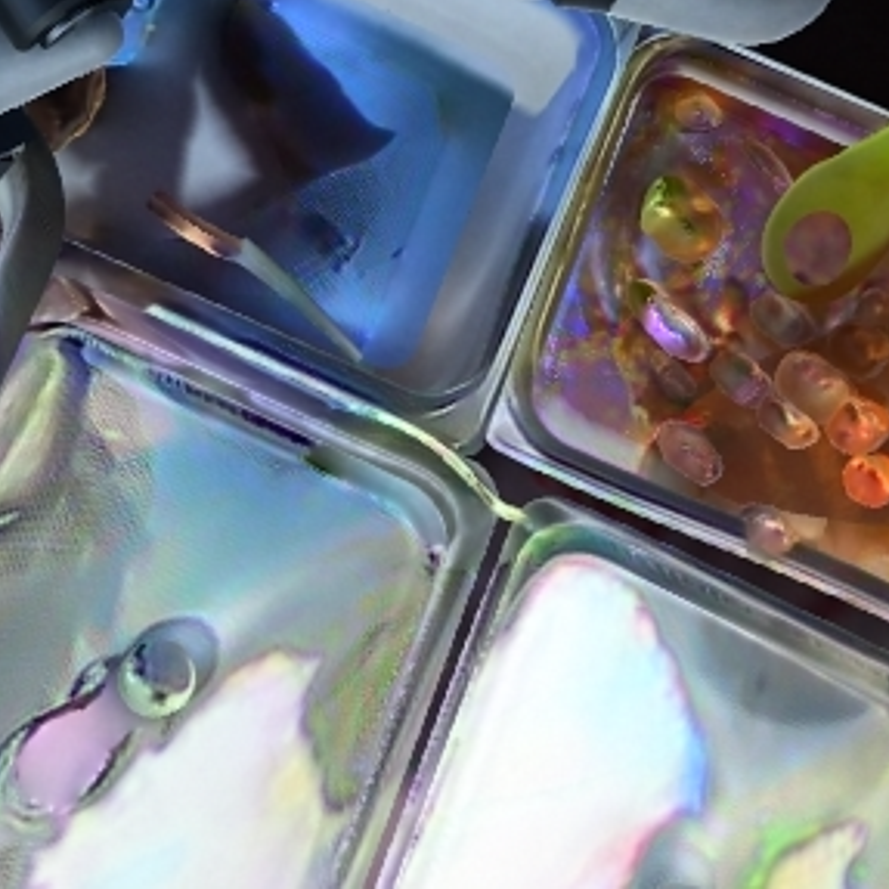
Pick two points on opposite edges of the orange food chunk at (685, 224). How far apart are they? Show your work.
Actual span ≈ 4.6 cm
Edges: (650, 189), (711, 250)
Span in the image = √((711 − 650)² + (250 − 189)²) = 86 px
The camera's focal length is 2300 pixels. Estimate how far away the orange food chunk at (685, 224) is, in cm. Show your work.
Distance = focal length × actual span / span in the image = 2300 × 4.6 / 86 = 123.0 cm
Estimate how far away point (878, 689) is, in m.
1.136
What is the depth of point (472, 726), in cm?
109.8
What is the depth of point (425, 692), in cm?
110.4
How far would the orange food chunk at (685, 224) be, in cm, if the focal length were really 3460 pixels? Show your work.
Distance = focal length × actual span / span in the image = 3460 × 4.6 / 86 = 185.1 cm
